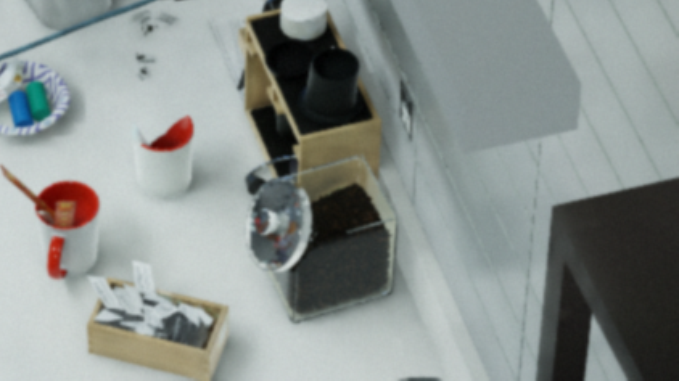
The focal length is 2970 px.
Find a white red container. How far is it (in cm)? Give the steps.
Location: (169, 172)
Edge pixels: (135, 156), (191, 156)
Apparent size = 191 - 135 = 56 px
True size ≈ 8.1 cm
Depth = focal length * true size / apparent size = 2970 * 8.1 / 56 = 429.6 cm
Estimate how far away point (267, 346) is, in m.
4.09
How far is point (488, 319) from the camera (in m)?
3.86
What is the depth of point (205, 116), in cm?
441.3
